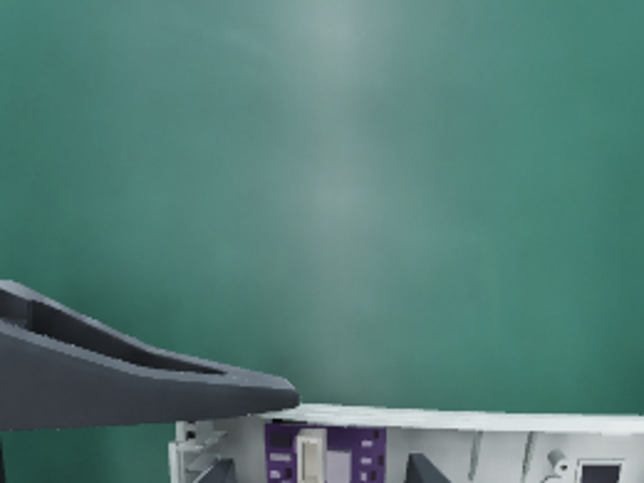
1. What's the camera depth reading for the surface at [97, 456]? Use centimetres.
18.5 cm
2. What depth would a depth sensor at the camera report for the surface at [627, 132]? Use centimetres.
18.7 cm
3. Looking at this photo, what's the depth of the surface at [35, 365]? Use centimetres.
8.0 cm
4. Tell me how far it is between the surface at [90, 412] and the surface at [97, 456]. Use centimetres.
12.0 cm
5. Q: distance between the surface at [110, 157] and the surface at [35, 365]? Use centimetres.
12.3 cm
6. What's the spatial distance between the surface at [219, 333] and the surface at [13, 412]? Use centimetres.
11.0 cm
